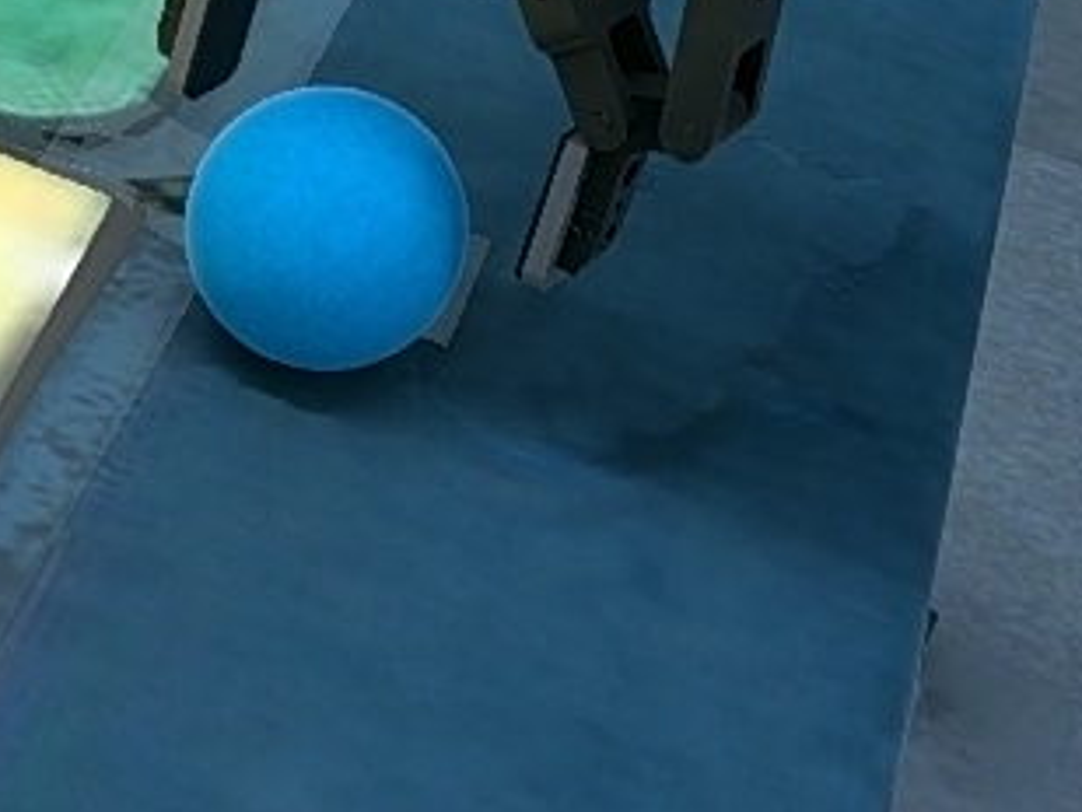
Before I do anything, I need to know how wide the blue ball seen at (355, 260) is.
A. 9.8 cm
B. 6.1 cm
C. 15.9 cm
B.
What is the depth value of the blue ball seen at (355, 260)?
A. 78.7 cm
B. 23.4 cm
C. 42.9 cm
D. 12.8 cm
A.
